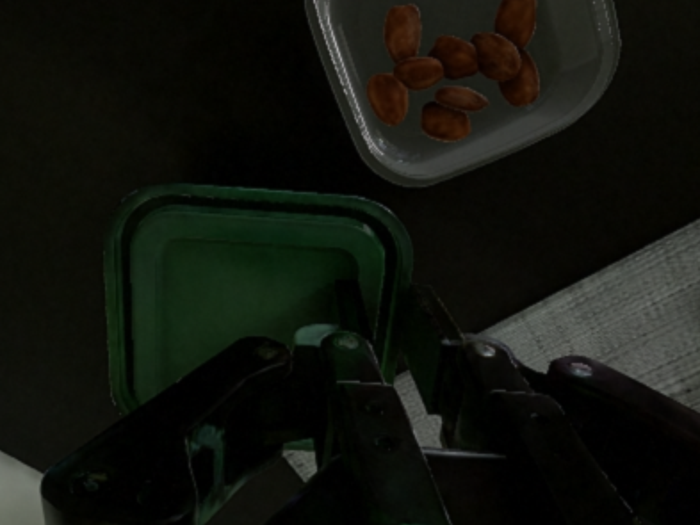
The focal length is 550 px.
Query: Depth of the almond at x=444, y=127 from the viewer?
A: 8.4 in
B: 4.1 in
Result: A
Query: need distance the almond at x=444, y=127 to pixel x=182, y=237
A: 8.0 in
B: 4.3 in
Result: B
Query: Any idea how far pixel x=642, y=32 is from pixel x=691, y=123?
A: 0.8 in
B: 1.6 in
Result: B
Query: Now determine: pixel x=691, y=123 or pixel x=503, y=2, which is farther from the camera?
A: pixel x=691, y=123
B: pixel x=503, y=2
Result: A
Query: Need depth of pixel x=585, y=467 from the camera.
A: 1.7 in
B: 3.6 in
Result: B
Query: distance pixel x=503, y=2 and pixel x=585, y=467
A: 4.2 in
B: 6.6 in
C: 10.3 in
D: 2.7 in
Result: B
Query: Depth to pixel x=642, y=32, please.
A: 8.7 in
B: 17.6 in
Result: A
